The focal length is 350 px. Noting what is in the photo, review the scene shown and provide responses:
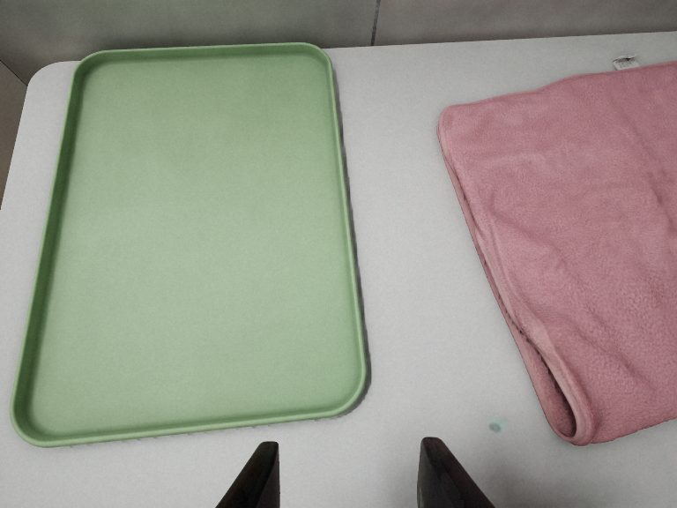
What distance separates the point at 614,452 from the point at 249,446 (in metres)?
0.28

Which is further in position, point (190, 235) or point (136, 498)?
point (190, 235)

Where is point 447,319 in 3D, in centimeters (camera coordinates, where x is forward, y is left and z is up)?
(29.9, -9.4, -5.7)

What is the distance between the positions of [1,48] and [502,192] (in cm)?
53.9

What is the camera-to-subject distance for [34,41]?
1.200 feet

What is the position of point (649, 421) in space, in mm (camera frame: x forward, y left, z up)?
(265, -237, -127)

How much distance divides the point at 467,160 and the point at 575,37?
9.40 inches

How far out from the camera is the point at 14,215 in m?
0.32

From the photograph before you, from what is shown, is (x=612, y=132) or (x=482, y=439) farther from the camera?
(x=612, y=132)

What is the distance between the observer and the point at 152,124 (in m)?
0.35

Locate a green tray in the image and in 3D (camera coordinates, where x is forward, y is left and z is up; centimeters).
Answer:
(137,279), at (29.9, 17.3, -2.2)

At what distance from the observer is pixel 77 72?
0.35 m

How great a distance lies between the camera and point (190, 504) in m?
0.25

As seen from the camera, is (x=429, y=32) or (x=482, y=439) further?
(x=429, y=32)

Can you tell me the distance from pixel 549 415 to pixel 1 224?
19.60 inches

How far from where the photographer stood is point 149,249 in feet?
1.01

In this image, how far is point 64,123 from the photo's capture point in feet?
1.09

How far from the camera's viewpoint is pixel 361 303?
30.1cm
